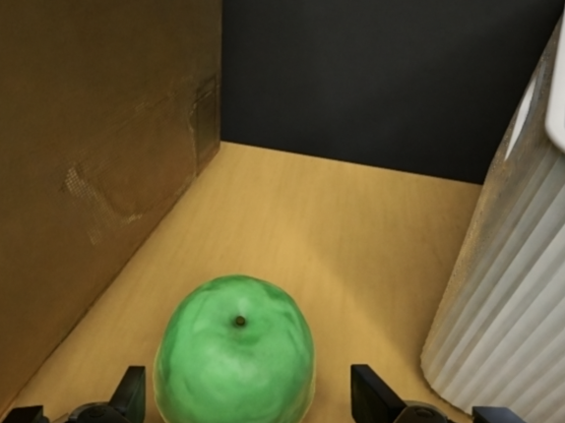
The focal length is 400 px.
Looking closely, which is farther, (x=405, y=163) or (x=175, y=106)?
(x=405, y=163)

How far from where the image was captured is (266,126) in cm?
45.1

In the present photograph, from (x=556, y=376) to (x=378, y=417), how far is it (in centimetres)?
8.7

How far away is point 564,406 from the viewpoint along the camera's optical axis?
0.199 meters

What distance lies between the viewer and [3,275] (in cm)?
16.6

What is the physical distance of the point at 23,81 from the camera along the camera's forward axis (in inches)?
5.68

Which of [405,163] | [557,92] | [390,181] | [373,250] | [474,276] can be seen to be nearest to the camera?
[557,92]

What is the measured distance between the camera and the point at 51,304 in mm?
206

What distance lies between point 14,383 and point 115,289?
0.080 meters

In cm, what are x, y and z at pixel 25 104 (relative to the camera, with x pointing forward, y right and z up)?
(14.9, -10.8, 4.5)

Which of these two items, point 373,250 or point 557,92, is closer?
point 557,92

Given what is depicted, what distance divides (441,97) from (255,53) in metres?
0.182

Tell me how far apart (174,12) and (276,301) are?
18.3 centimetres

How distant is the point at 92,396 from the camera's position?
211 mm

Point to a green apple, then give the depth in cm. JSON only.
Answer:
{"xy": [249, 352], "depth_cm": 17.1}

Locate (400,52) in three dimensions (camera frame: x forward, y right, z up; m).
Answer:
(0.383, 0.102, 0.146)

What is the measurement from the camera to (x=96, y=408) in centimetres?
12.1

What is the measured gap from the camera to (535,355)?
0.189m
